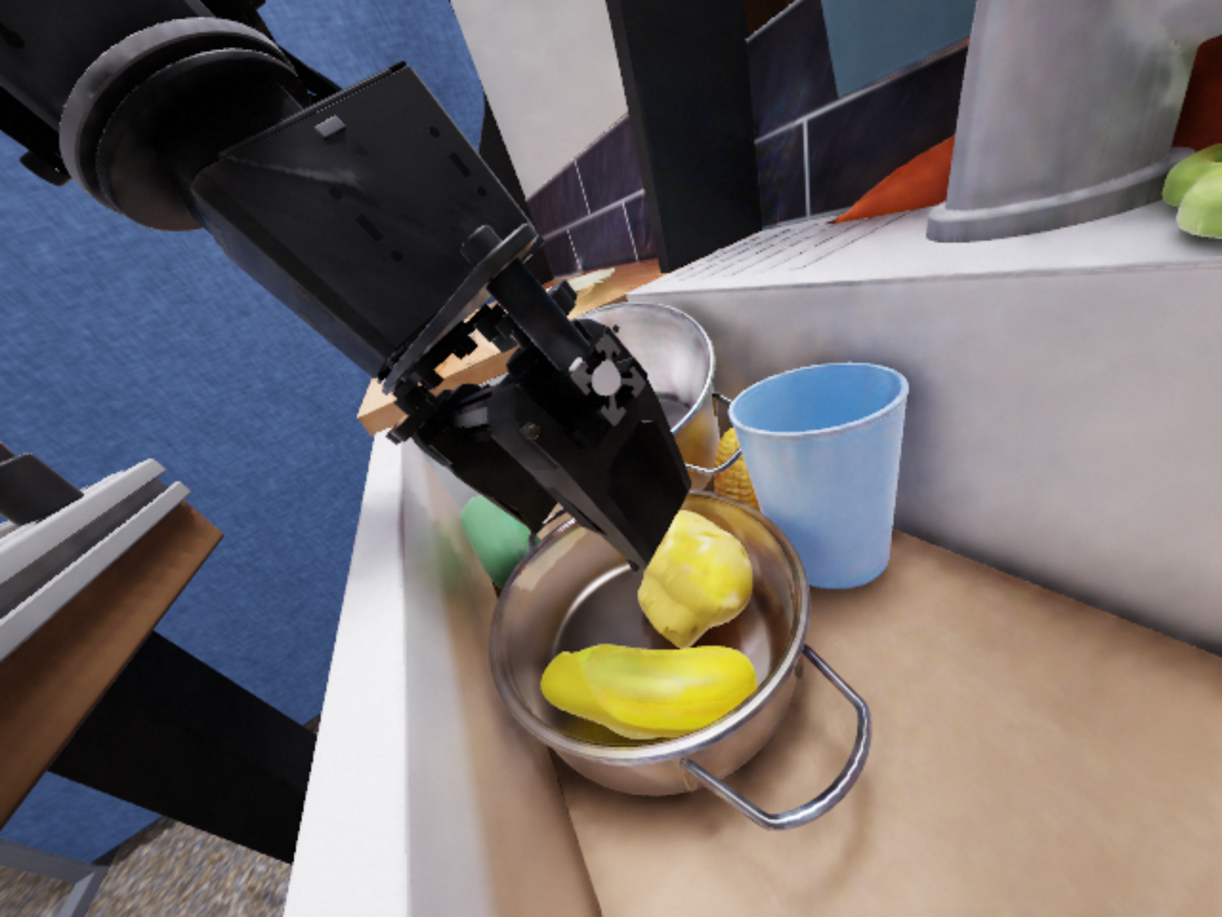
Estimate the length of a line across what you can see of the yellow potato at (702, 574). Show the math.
Physical span ≈ 3.8 cm
Opposite edges: (667, 637), (726, 533)
Span in pixels = √((726 - 667)² + (637 - 533)²) = 120 px
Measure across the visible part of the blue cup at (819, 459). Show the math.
Physical span ≈ 7.6 cm
Opposite edges: (819, 365), (819, 586)
Span in pixels = 586 - 365 = 221 px
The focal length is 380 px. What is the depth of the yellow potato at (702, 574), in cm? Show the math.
Distance = focal length · physical span / span in pixels = 380 · 3.8 / 120 = 12.0 cm
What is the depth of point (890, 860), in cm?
7.8
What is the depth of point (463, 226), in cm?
7.8
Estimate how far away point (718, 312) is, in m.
0.171
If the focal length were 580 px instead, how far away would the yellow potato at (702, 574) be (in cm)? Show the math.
Distance = focal length · physical span / span in pixels = 580 · 3.8 / 120 = 18.4 cm
